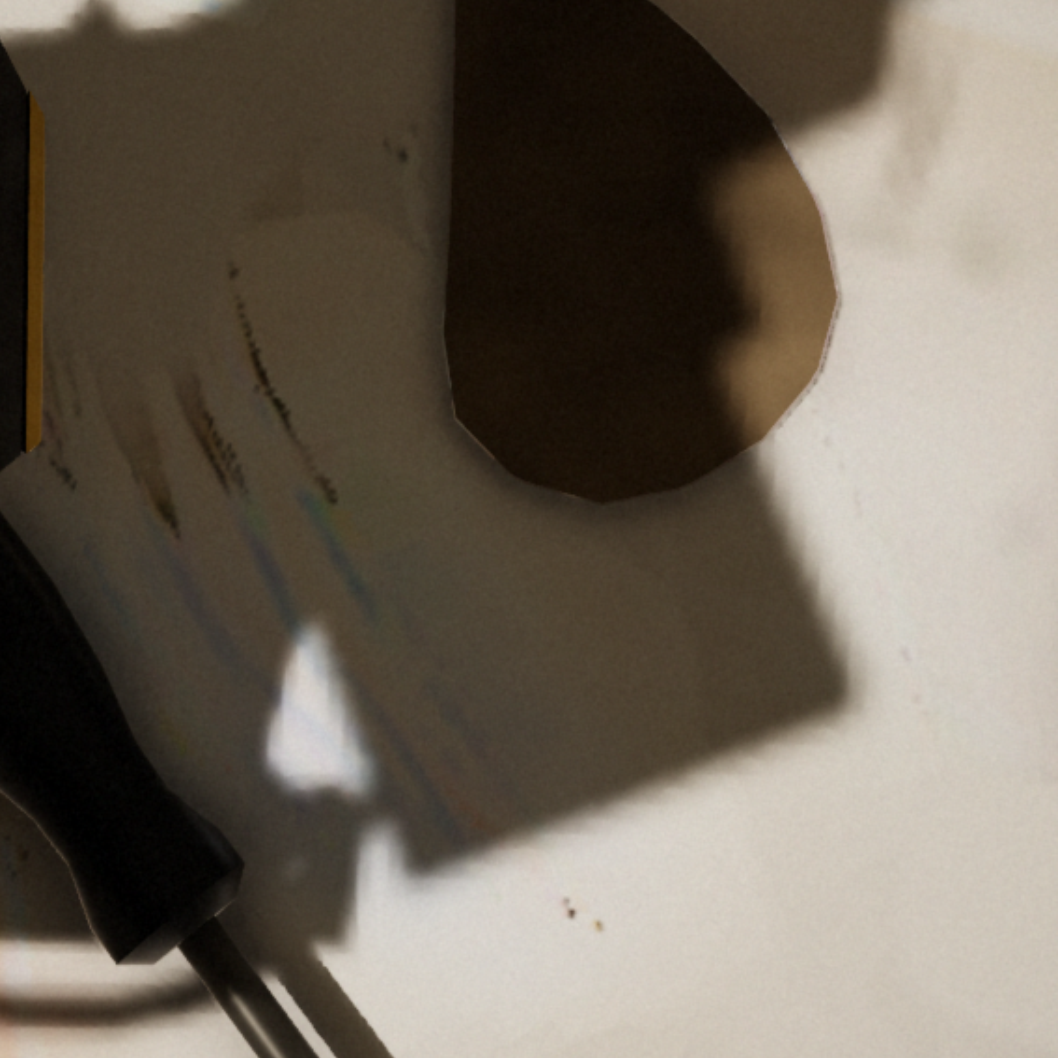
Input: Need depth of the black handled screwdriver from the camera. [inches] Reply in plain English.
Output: About 7.1 inches.
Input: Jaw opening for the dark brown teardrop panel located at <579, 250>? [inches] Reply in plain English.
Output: Somewhere near 2.2 inches.
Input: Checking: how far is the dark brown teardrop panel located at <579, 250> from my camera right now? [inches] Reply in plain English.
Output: Estimated at 7.8 inches.
